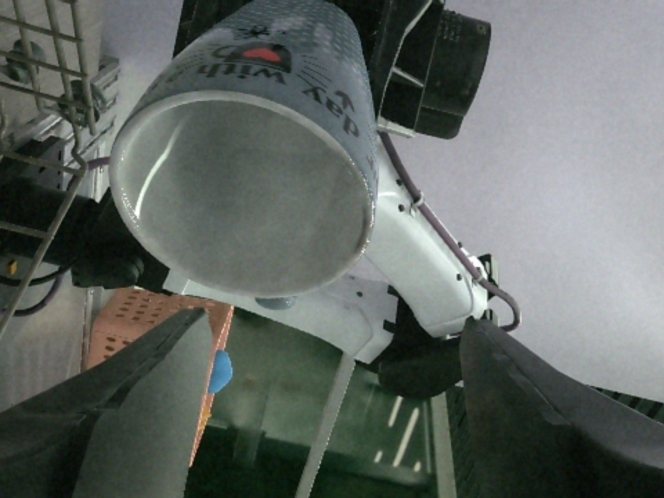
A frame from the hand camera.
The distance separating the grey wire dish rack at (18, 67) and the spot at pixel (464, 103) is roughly 28.9 centimetres.
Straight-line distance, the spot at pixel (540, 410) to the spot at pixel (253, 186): 14.9 centimetres.
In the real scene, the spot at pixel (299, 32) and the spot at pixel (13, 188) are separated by 42.6 centimetres, point to point.
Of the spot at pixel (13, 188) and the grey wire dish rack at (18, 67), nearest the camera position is the grey wire dish rack at (18, 67).
